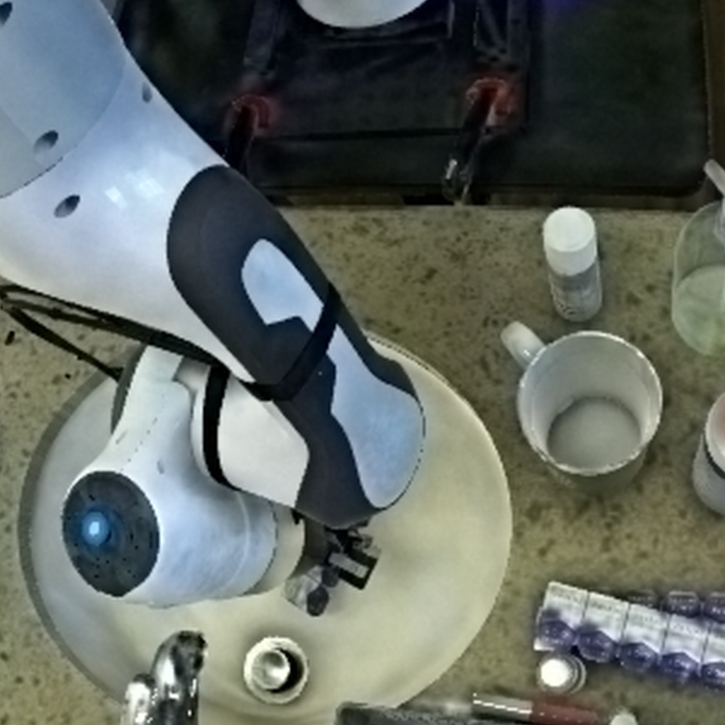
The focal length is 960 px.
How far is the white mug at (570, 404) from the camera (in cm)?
60.9
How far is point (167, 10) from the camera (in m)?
0.927
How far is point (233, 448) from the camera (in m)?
0.531
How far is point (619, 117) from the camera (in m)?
0.740
